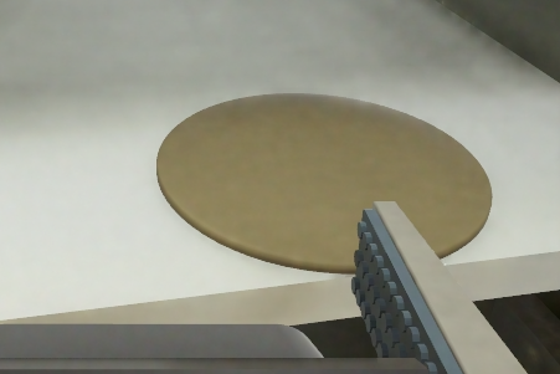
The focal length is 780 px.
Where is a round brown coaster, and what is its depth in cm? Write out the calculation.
Position in the image: (282, 160)
Endpoints: (156, 162), (491, 204)
Span in pixels = √((491 - 156)² + (204 - 162)²) = 338 px
Actual span ≈ 9.7 cm
Depth = focal length × actual span / span in pixels = 780 × 9.7 / 338 = 22.4 cm
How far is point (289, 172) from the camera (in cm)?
23.2
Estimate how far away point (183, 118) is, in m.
0.269
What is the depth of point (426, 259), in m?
0.126
